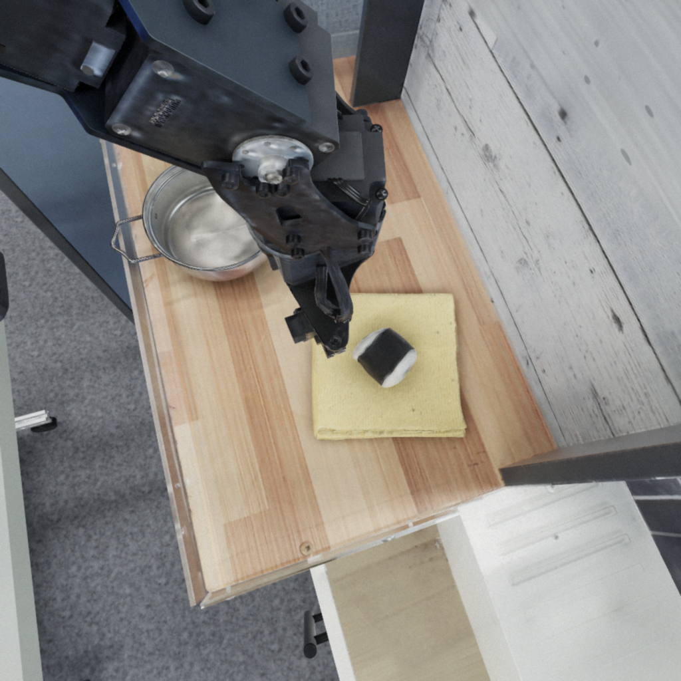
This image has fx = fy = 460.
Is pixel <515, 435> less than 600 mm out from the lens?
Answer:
Yes
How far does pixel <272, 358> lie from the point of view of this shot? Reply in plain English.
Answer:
Relative to the camera, pixel <272, 358> sits at a depth of 326 mm.
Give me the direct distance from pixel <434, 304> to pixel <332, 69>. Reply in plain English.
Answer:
A string stretched from pixel <434, 304> to pixel <332, 69> would measure 241 mm.
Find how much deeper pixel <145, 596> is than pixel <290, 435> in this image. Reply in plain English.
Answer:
The front-to-back separation from pixel <290, 435> back to pixel <145, 596> is 482 mm.
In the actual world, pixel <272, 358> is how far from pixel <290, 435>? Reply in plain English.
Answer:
The direct distance between pixel <272, 358> and pixel <290, 435> works out to 56 mm.
